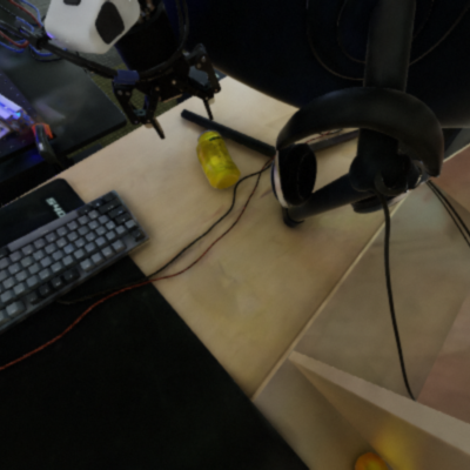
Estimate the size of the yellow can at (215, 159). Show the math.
Actual size ≈ 12.9 cm
Endpoints: (202, 132), (229, 186)
Size in pixels = √((229 - 202)² + (186 - 132)²) = 60 px
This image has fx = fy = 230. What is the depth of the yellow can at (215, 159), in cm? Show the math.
Distance from the camera = focal length · actual size / size in pixels = 230 · 12.9 / 60 = 49.5 cm
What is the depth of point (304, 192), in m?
0.393
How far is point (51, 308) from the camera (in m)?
0.390
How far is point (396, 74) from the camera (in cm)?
23.6
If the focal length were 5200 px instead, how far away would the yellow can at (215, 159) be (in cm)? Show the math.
Distance from the camera = focal length · actual size / size in pixels = 5200 · 12.9 / 60 = 1118.0 cm
